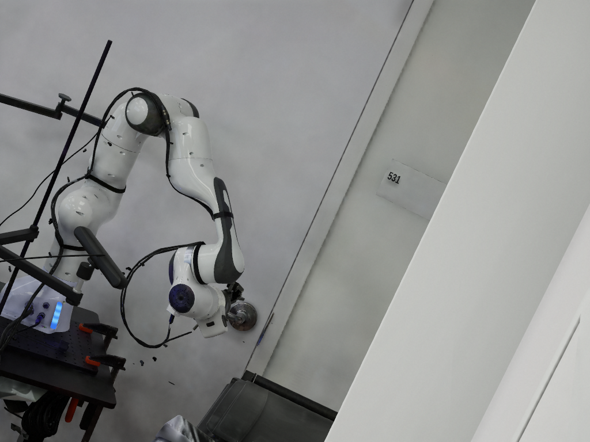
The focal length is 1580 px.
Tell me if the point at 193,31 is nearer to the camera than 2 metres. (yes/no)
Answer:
No
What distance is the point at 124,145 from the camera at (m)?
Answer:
4.01
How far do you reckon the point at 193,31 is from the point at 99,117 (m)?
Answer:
0.39
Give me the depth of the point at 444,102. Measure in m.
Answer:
4.49
